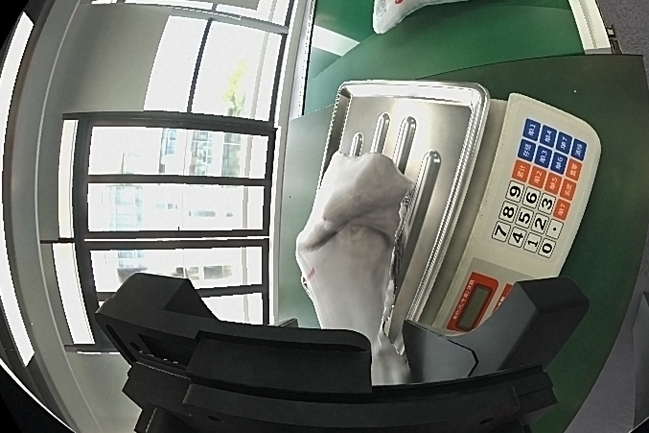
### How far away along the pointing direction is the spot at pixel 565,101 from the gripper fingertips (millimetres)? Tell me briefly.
Around 121 mm to go.

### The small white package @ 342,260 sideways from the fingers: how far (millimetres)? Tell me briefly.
7 mm to the left, roughly.

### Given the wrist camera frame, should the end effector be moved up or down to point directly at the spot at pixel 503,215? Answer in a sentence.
I'd say up.

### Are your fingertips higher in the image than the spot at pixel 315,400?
Yes.

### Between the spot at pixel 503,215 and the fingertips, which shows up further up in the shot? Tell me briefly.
In the shot, the spot at pixel 503,215 appears further up.

